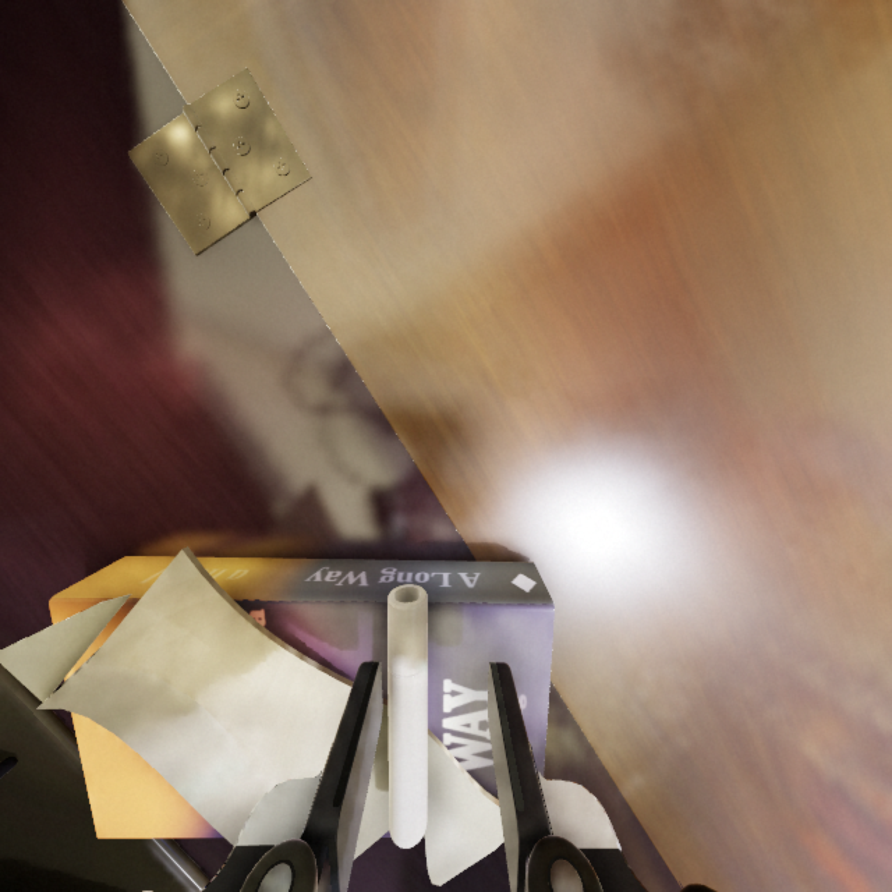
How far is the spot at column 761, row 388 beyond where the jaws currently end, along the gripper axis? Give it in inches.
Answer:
About 2 inches, forward only.
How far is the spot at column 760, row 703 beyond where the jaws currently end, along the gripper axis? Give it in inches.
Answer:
About 2 inches, forward only.
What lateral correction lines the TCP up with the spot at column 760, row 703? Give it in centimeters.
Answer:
Maybe 17 centimeters to the right.
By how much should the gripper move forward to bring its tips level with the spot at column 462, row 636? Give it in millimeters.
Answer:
17 millimeters ahead.
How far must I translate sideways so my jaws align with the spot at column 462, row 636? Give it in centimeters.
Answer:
Around 1 centimeter to the right.
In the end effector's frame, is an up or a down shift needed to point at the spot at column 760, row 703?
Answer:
Shift down.
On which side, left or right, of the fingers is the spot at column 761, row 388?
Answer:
Right, that's it.
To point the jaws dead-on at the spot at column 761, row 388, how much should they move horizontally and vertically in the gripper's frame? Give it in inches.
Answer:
Move 6 inches to the right and 4 inches up.
